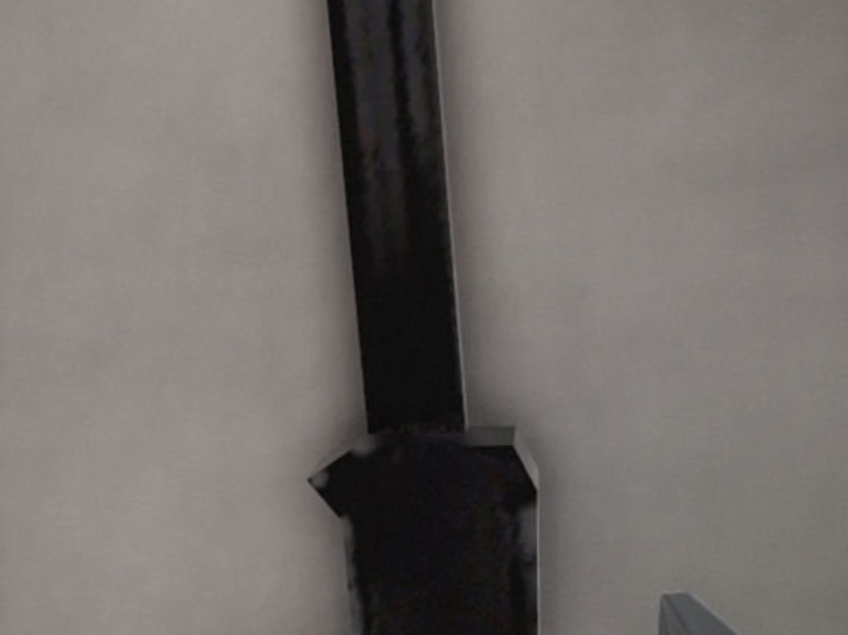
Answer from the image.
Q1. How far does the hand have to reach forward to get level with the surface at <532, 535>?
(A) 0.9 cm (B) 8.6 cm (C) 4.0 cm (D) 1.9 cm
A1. (C) 4.0 cm

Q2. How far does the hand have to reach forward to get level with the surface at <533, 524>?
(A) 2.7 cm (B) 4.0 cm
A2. (B) 4.0 cm

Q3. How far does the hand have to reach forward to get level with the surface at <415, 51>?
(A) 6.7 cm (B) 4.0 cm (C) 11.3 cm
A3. (A) 6.7 cm

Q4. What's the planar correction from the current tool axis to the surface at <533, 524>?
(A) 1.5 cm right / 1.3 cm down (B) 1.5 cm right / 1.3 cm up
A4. (A) 1.5 cm right / 1.3 cm down

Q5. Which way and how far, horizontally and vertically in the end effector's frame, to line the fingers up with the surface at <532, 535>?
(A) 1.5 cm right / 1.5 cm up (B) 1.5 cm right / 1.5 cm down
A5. (B) 1.5 cm right / 1.5 cm down

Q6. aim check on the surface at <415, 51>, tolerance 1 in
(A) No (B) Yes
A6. (A) No

